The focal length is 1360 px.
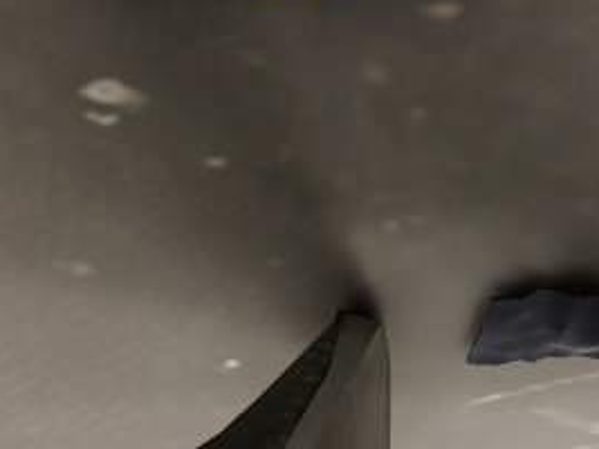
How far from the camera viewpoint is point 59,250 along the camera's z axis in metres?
0.144

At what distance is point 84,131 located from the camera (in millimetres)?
128

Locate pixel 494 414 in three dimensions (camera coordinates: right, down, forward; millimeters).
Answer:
(23, 23, 163)

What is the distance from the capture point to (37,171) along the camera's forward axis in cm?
13.4

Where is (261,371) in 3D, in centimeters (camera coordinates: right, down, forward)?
(-0.4, 1.7, 16.0)

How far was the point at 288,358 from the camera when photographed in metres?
0.157

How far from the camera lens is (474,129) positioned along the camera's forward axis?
0.399 feet

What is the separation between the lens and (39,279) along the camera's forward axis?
0.149m

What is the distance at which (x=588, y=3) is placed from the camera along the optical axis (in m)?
0.108

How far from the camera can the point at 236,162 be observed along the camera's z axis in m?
0.129
